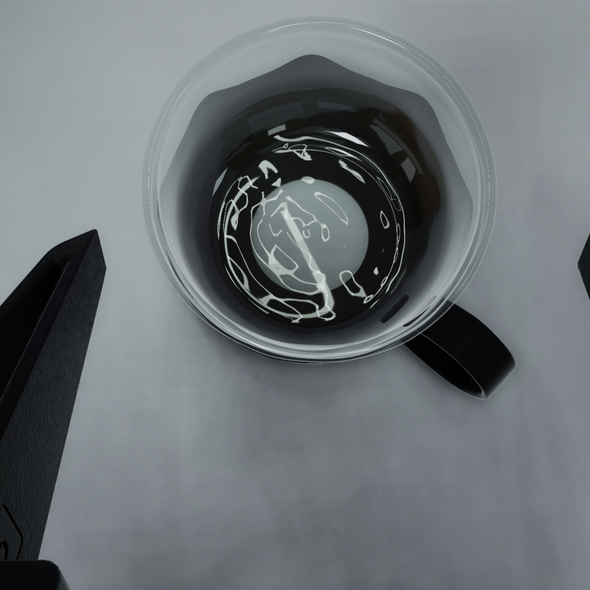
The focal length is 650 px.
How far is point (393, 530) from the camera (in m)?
0.18
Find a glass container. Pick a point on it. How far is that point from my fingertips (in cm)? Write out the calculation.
Where the fingertips would meet: pixel (344, 243), depth ≈ 12.8 cm
Glass container: pixel (311, 208), depth ≈ 18.3 cm
Forward = object depth - fingertip depth = 18.3 - 12.8 = 5.5 cm
Right of the fingertips ≈ -0.5 cm
Down from the fingertips ≈ -1.4 cm
Total distance = √(forward² + right² + down²) = √(5.5² + (-0.5)² + (-1.4)²) = 5.7 cm
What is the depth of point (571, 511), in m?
0.18
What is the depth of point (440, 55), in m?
0.20
